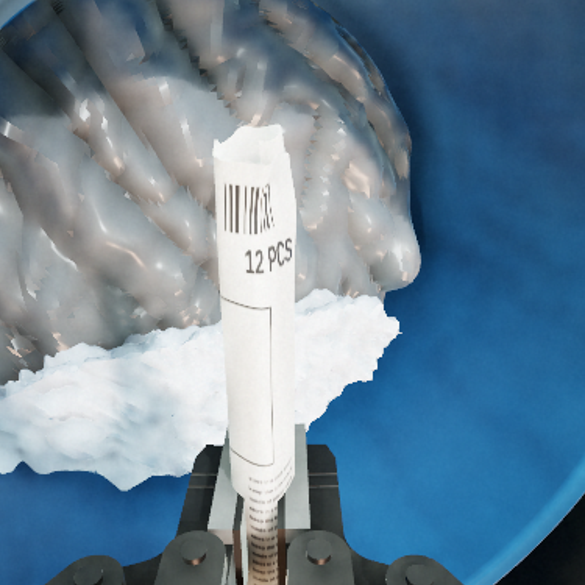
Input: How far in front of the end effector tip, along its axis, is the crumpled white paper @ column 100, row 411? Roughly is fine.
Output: 11 cm
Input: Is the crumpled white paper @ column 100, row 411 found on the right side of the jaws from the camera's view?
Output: no
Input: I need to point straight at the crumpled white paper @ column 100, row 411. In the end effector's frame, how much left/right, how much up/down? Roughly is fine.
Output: 8 cm to the left, 6 cm down
